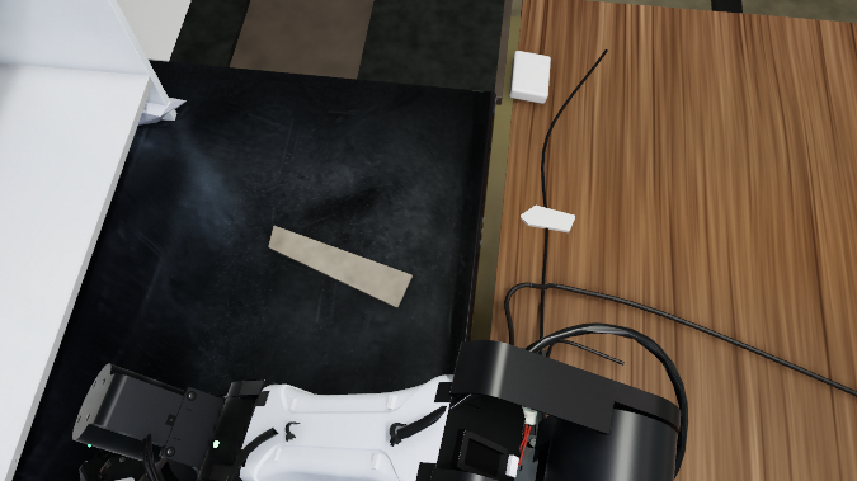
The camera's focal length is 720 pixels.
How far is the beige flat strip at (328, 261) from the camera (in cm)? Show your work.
True size ≈ 17.3 cm
Endpoints: (270, 238), (404, 291)
Apparent size = √((404 − 270)² + (291 − 238)²) = 144 px
Distance from the camera = focal length × true size / apparent size = 720 × 17.3 / 144 = 86.5 cm
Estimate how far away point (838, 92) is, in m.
0.98
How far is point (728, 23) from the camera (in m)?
1.03
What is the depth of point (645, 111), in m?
0.97
